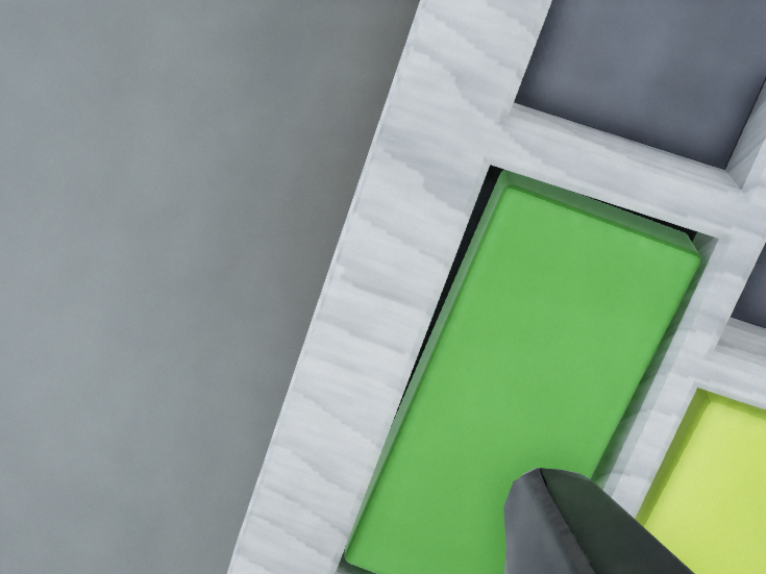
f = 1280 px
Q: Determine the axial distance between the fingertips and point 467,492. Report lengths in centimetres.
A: Approx. 2.5 centimetres.
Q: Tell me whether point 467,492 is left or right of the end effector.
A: Hmm, right.
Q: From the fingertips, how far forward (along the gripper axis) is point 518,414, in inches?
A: Approximately 1.0 inches.
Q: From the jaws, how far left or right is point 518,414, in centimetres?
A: Maybe 2.6 centimetres to the right.
